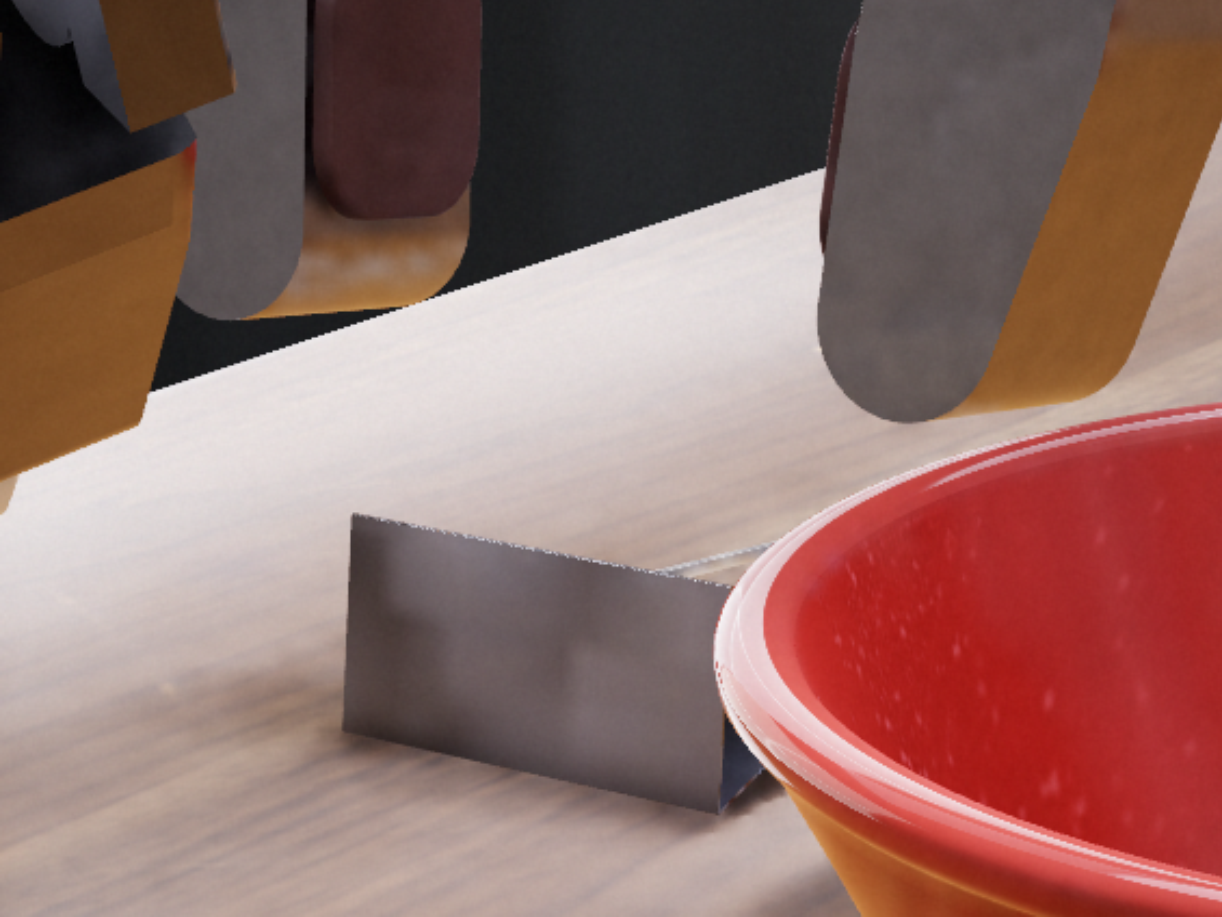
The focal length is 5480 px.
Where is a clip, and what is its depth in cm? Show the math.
Pixel: (509, 639)
Edge pixels: (548, 776), (563, 554)
Apparent size = √((563 − 548)² + (776 − 554)²) = 223 px
Real size ≈ 2.5 cm
Depth = focal length × real size ÷ apparent size = 5480 × 2.5 ÷ 223 = 61.4 cm
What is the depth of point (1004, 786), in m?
0.512
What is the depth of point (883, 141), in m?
0.558
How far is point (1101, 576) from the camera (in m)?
0.527
